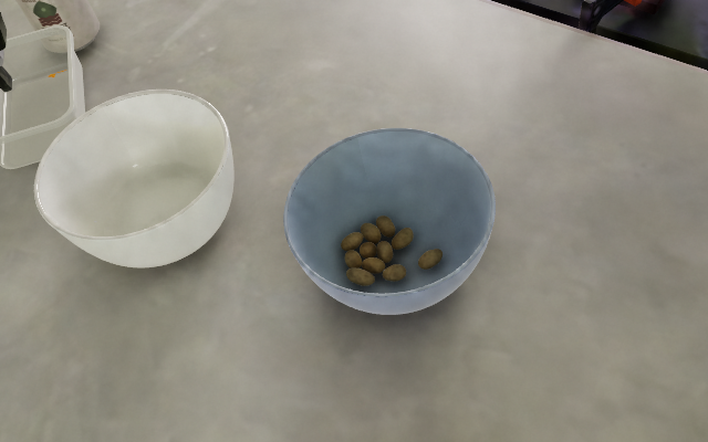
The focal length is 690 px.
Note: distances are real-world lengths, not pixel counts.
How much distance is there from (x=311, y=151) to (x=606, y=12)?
0.33 m

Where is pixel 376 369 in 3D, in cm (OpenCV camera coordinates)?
(1.6, 10.7, 49.4)

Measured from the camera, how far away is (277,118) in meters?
0.66

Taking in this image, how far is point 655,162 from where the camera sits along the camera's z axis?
569mm

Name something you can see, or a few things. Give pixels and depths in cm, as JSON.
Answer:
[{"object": "nut", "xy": [357, 274], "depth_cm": 52.2}, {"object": "bowl", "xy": [121, 179], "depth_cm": 61.6}]

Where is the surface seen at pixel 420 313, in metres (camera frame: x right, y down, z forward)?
(0.050, 0.069, 0.516)

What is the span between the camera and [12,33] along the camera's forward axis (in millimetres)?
804

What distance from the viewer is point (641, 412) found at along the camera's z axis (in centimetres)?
45.1

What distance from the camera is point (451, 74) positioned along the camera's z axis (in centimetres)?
66.4

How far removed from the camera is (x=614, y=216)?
21.42 inches

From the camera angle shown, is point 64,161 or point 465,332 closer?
point 465,332

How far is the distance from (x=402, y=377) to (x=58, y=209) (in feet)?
0.99

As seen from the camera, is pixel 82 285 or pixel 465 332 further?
pixel 82 285

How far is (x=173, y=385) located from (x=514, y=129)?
0.36 m

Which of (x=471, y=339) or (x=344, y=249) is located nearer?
(x=471, y=339)

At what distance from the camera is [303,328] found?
521 millimetres

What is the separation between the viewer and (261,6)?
771 millimetres

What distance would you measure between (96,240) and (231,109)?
229mm
